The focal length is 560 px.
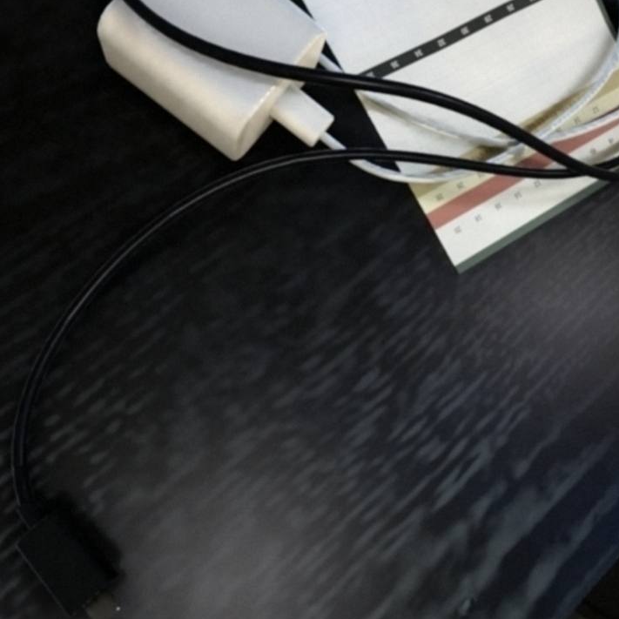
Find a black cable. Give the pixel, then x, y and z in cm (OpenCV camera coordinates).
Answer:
(74, 550), at (-5.5, 5.6, 13.9)

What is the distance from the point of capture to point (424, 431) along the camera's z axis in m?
0.168

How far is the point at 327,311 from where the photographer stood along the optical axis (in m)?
0.167

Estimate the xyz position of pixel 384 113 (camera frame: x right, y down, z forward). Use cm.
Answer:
(2.4, -6.3, 17.4)

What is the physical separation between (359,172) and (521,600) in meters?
0.141

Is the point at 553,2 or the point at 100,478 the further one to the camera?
the point at 553,2

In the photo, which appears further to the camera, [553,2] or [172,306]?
[553,2]

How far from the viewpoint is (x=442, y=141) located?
0.576ft

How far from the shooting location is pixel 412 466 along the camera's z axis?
0.167 m

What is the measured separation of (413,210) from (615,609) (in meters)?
0.417

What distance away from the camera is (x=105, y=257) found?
158 millimetres

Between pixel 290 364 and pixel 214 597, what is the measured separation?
0.064 metres

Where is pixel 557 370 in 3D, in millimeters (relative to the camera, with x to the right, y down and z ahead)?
(82, 20, 178)

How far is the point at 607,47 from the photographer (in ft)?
0.605

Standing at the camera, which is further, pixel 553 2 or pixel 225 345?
pixel 553 2

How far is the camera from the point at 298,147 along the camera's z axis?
0.170 metres

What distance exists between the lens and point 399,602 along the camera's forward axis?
16.2cm
